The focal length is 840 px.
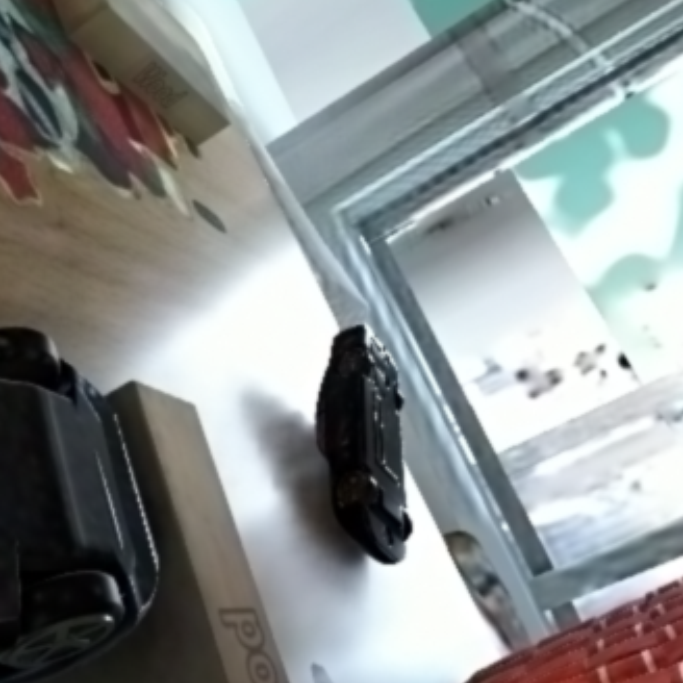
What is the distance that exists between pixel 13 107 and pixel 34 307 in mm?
55

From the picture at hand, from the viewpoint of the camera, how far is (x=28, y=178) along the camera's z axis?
155 mm

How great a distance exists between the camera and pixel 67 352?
0.137m

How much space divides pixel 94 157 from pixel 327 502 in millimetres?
108

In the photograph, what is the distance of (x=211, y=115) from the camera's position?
275 millimetres

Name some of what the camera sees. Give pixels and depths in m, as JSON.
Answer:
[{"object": "wooden block", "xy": [148, 69], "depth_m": 0.242}]

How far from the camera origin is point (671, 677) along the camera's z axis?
151mm

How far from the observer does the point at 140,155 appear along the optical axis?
0.225 m

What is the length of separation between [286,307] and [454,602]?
0.390 feet

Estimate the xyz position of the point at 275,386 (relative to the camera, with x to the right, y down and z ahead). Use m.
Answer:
(-0.020, 0.012, 0.234)

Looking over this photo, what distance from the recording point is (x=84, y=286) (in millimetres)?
154

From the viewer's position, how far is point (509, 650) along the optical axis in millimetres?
1301

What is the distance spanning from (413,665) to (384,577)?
25mm

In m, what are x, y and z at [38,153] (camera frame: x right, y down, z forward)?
(-0.063, -0.039, 0.165)

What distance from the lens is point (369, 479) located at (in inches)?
8.67
